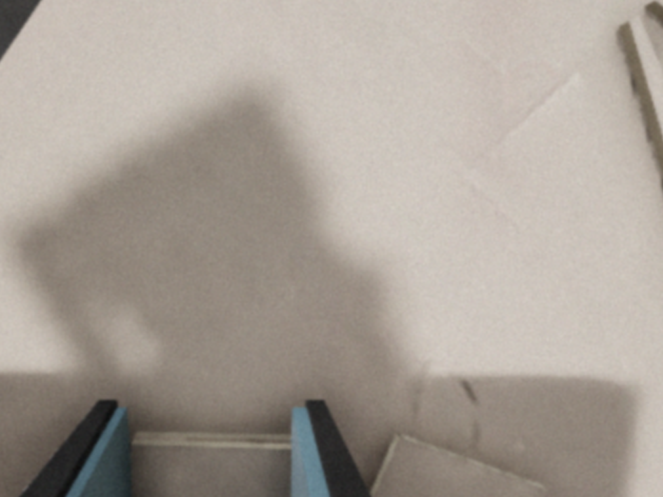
Work out how far point 71,254 is from the camera's viewpoint. I need it in centimetres. No need to be exact. Digits only.
8
Length of the straight line joining point 170,385 and point 421,440? I need it in centimetres. No need to be exact. Digits only.
6
So is point 551,242 further from the camera than 22cm, would you say? Reply YES or NO.
NO
Estimate the distance that separates point 71,254 and point 484,254. I need it in centimetres. No need to be exact. Digits only.
9
depth from camera for point 484,254
I need it in centimetres. No need to be exact. Digits only.
10
Estimate how far from the lens point 421,440 is. I need it in centimetres. No need to be exact. Digits only.
10
depth from camera for point 212,442
I need it in centimetres. No need to be exact. Digits only.
8
At what distance from the camera does point 170,385 appear? I need it in centimetres. No need to be exact. Digits only.
8
